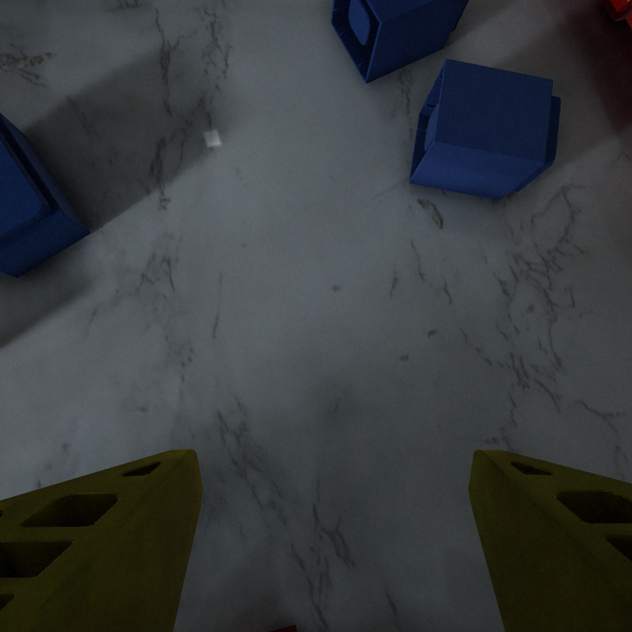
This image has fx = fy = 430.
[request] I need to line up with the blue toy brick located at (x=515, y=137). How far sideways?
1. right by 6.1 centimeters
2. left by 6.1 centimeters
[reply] 1.
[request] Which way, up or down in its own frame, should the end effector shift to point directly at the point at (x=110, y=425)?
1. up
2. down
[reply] 2.
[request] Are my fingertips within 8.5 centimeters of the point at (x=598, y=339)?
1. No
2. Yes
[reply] 1.
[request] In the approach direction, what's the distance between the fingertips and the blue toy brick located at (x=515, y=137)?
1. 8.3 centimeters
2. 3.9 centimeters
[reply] 1.
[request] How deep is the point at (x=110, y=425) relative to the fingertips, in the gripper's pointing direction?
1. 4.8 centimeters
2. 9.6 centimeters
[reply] 1.
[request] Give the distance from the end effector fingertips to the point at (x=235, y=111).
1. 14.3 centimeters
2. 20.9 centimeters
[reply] 1.
